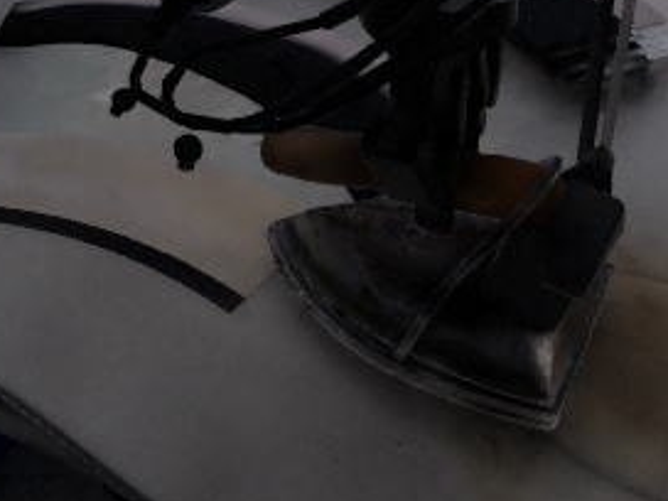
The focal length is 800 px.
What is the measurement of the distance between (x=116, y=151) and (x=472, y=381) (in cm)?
38.9

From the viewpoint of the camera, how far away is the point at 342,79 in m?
0.222

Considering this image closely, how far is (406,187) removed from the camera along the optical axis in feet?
1.255

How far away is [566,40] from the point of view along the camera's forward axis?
608 millimetres

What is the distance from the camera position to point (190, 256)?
604mm

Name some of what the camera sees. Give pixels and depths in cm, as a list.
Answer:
- clothes iron (458, 300): 46.6 cm

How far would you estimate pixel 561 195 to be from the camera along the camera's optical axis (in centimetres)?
41.9

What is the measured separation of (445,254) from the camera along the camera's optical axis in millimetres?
489

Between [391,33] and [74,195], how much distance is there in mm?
509

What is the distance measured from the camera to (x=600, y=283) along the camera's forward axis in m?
0.498

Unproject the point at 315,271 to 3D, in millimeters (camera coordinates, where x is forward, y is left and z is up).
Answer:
(527, 12, -14)

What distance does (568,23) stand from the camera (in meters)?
0.621

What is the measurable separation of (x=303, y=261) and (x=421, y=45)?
32.5cm

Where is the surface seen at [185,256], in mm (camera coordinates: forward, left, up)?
(604, 113, -4)
